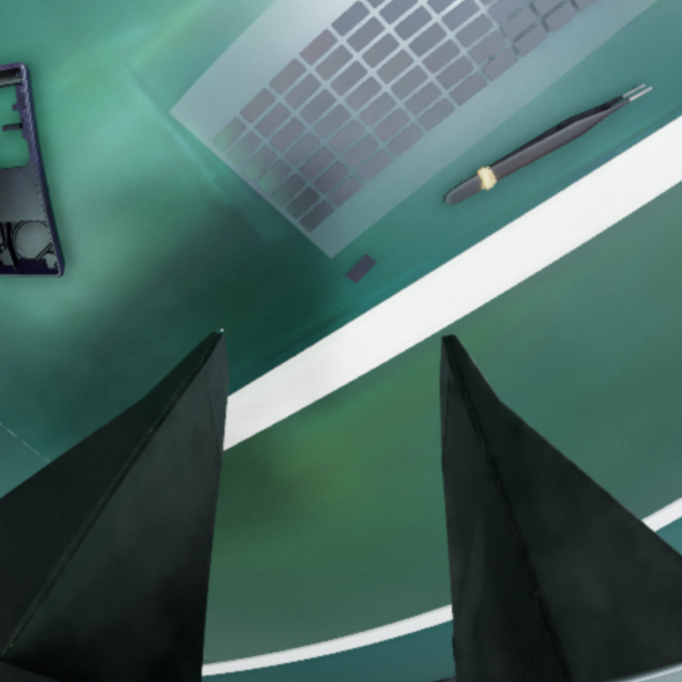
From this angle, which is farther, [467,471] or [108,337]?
[108,337]

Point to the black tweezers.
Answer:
[548,145]

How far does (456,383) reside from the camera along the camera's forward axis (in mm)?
86

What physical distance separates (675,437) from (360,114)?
15.87 inches

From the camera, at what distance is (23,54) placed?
0.202 meters

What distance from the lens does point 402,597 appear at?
557mm

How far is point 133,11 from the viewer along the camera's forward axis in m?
0.195

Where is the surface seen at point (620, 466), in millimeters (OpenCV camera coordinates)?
(257, 122, 420)

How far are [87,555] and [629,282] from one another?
1.092 ft

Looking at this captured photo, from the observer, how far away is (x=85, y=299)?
0.294 m

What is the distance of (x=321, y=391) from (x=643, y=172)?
0.804 ft

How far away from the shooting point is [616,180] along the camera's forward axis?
0.251 metres

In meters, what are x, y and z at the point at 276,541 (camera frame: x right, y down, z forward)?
(-0.063, 0.194, 0.467)

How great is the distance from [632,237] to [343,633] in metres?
0.614

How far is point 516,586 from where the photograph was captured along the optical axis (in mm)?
52

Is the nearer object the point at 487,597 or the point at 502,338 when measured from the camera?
the point at 487,597

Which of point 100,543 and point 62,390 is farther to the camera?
point 62,390

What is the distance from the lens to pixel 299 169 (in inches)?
9.72
